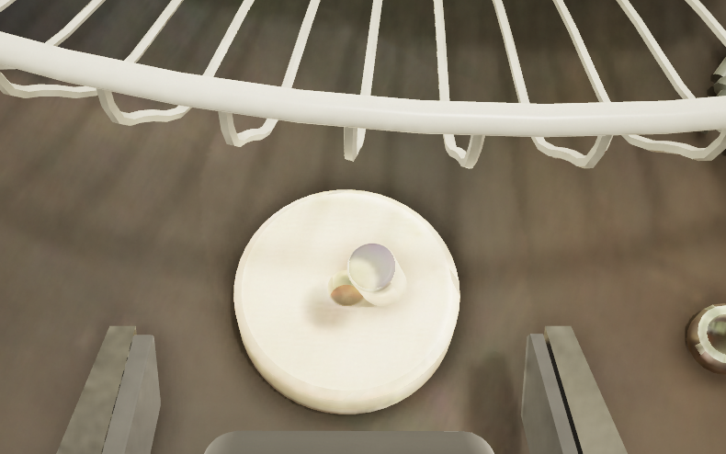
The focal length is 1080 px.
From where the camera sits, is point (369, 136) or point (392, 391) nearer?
point (392, 391)

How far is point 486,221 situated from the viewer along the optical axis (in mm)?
215

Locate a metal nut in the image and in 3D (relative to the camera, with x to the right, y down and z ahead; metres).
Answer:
(715, 335), at (0.066, 0.021, 0.206)

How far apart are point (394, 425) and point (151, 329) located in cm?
4.9

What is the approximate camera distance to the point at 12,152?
0.219 m

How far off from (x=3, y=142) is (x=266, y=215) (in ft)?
0.187

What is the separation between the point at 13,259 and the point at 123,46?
5.2 cm

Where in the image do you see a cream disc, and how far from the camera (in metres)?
(374,287), 0.179 metres

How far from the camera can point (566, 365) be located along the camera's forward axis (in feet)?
0.529

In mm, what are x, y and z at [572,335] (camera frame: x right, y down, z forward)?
(32, 17, 168)

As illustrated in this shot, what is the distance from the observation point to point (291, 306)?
193 millimetres

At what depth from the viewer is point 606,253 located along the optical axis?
8.38 inches

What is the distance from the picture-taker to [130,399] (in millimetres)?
153

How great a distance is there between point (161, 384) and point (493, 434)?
2.44 inches

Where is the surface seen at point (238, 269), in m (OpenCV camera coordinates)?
(-0.023, 0.008, 0.197)

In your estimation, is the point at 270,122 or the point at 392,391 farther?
the point at 392,391

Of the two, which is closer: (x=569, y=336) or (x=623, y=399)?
(x=569, y=336)

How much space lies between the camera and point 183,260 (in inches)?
8.27

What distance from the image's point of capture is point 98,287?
207mm
